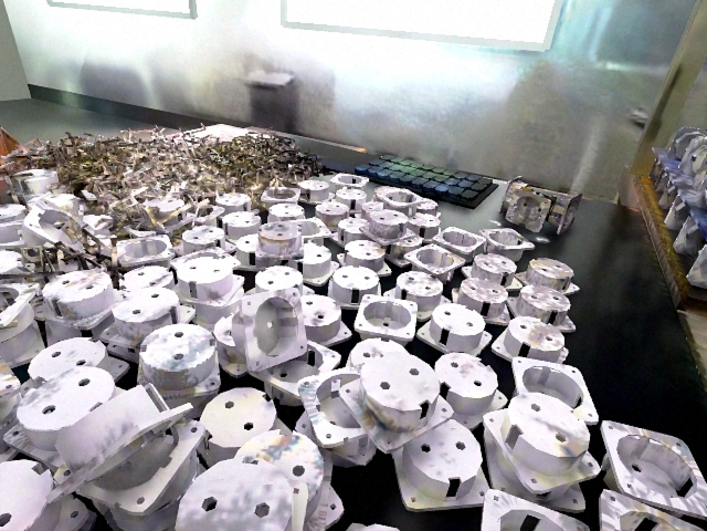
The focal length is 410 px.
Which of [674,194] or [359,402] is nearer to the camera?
[359,402]

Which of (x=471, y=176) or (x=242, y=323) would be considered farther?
(x=471, y=176)

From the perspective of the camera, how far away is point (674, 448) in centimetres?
22.7

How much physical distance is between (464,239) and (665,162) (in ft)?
1.277

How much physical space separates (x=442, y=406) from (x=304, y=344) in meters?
0.098

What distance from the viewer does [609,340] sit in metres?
0.338

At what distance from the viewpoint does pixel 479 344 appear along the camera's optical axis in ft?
1.039

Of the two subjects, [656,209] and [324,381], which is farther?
[656,209]

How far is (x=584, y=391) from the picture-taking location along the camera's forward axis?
0.260 metres

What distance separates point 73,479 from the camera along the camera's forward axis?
150mm

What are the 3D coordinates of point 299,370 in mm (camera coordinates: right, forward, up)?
(-37, 281, -71)

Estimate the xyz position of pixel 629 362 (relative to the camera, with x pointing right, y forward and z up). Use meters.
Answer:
(0.212, 0.316, -0.074)

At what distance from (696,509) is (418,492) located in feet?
0.435

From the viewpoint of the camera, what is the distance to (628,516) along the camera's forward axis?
19.7 cm

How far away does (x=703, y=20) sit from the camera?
664mm

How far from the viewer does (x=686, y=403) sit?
28.4 cm

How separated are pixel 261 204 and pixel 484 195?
325mm
